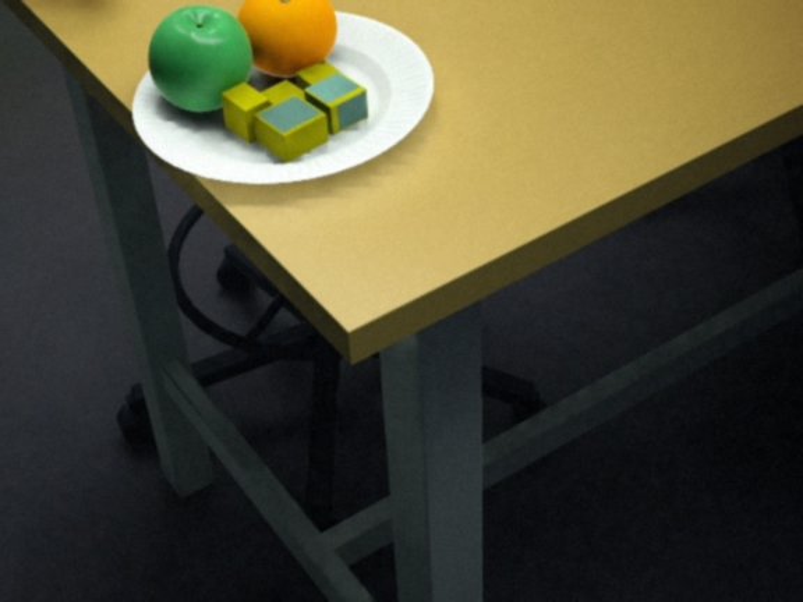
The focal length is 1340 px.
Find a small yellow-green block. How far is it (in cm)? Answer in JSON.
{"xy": [239, 98], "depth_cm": 97.6}
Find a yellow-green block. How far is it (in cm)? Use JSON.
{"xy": [339, 95], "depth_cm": 97.2}
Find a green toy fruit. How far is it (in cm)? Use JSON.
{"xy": [212, 50], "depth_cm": 96.6}
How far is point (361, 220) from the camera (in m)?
0.909
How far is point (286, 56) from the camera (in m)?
1.005
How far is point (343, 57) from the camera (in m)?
1.051
